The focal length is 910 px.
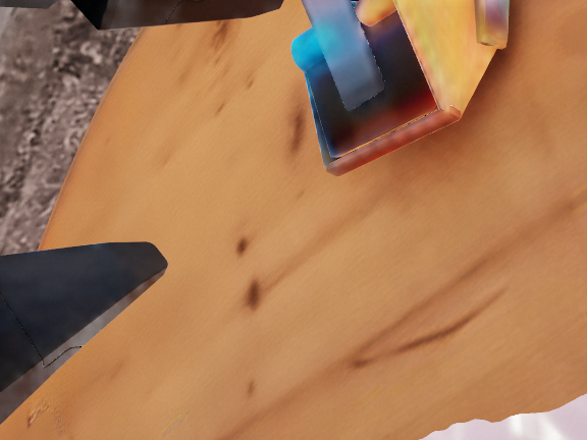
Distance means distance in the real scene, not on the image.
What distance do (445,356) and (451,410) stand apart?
0.056 feet

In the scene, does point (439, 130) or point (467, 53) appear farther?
point (439, 130)

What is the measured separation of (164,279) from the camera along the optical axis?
438 millimetres

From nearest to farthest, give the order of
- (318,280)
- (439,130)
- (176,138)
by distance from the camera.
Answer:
(439,130) → (318,280) → (176,138)

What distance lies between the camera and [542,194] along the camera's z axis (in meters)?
0.263

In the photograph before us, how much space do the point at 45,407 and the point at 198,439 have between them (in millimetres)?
168

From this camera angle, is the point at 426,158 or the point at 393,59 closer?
the point at 393,59

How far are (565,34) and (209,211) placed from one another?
0.198m

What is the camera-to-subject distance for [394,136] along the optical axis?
0.928 feet

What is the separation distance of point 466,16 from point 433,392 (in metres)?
0.117

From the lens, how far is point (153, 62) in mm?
544

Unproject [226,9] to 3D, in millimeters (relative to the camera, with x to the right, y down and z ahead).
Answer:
(-14, -45, 195)

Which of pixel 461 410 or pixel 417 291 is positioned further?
pixel 417 291

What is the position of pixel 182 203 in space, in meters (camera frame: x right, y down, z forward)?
(-0.055, -0.008, 0.449)

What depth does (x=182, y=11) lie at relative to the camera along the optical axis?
0.179 meters

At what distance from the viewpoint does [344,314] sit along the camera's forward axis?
1.043ft

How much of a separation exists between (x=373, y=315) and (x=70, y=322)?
110mm

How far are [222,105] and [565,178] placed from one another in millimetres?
227

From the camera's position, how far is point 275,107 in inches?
16.00

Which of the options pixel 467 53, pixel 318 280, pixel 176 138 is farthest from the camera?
pixel 176 138

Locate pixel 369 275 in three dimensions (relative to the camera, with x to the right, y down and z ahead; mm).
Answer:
(26, 19, 314)

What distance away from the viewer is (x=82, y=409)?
46.3cm

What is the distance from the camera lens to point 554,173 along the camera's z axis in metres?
0.262
